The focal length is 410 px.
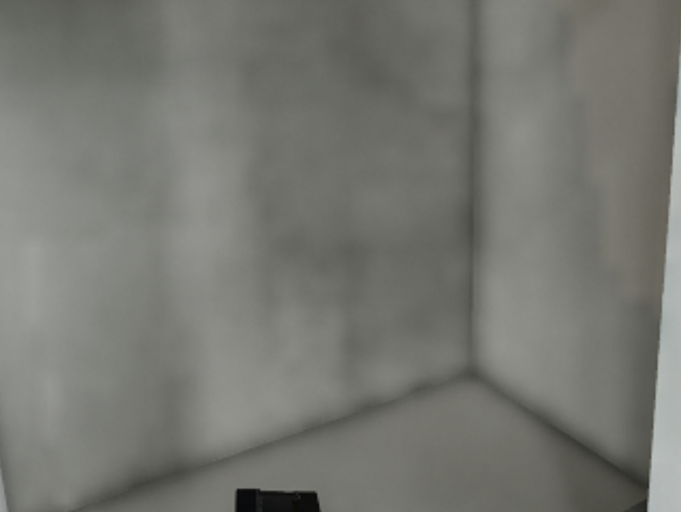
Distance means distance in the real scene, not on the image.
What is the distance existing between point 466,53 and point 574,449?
0.827 ft

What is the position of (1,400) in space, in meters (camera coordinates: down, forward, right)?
(0.072, 0.191, -0.173)

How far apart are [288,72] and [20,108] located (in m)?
0.143

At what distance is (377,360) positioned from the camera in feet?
1.049

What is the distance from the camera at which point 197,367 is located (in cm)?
24.6

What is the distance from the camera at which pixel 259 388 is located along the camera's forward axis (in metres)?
0.273

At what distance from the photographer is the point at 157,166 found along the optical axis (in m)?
0.198

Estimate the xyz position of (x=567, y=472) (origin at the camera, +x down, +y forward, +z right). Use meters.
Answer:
(0.110, 0.292, 0.113)

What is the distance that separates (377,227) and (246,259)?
0.093 meters

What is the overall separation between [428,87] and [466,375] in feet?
0.722

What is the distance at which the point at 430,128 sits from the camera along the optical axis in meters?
0.290

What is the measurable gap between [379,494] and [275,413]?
0.229 ft

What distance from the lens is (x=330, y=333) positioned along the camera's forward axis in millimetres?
292

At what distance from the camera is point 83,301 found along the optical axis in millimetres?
198

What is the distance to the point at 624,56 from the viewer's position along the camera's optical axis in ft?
0.752

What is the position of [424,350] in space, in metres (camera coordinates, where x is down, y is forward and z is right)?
(0.060, 0.341, 0.050)

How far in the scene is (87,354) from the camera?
0.682 feet

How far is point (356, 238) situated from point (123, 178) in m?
0.152
